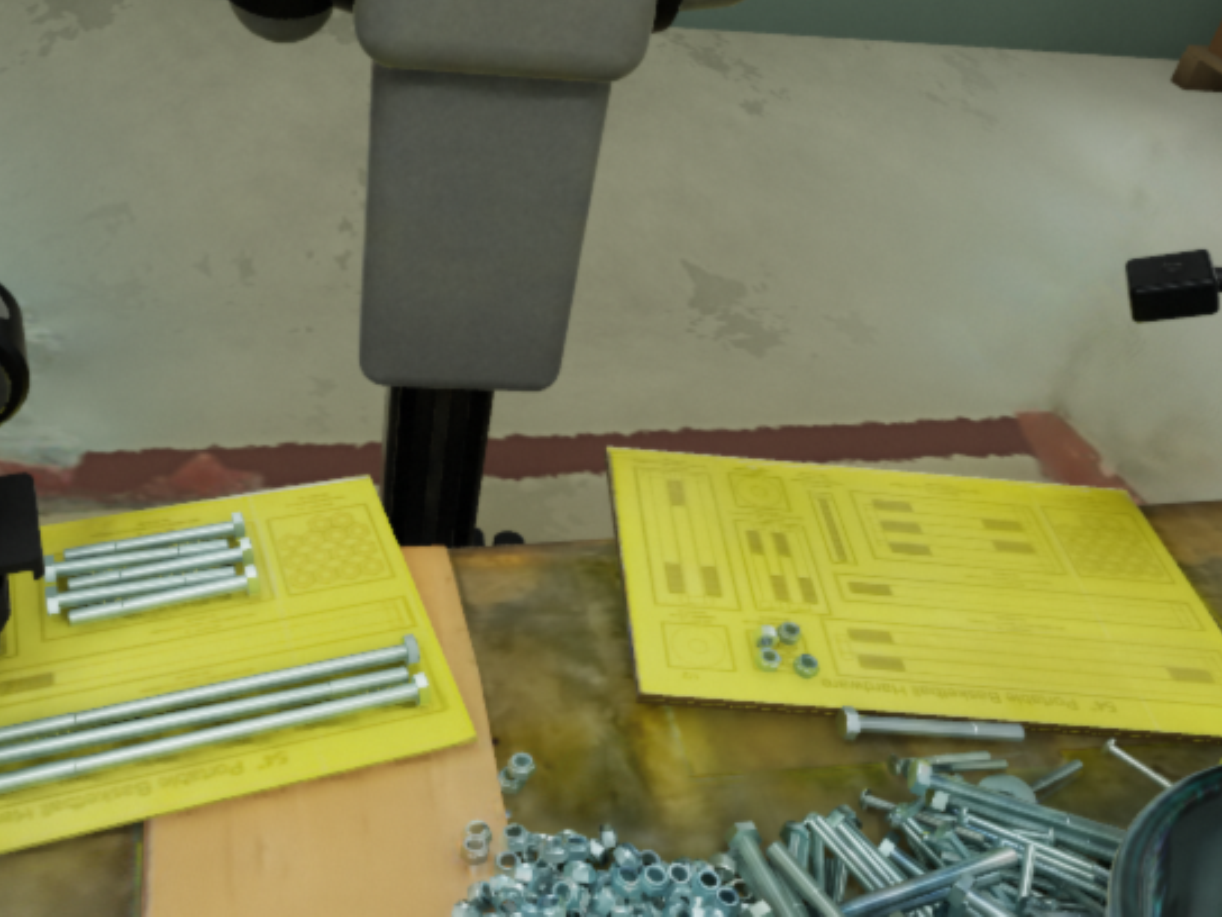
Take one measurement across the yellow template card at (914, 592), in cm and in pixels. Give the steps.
Physical size ≈ 38.1 cm
Edges: (622, 571), (1210, 615)
Apparent size = sqrt((1210 - 622)^2 + (615 - 571)^2) = 590 px
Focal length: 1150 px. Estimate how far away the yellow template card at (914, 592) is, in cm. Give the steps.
Distance = focal length * physical size / apparent size = 1150 * 38.1 / 590 = 74.3 cm
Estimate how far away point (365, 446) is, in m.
1.949
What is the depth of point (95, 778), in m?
0.574
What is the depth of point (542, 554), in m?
0.742
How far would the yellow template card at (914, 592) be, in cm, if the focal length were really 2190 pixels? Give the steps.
Distance = focal length * physical size / apparent size = 2190 * 38.1 / 590 = 141.4 cm
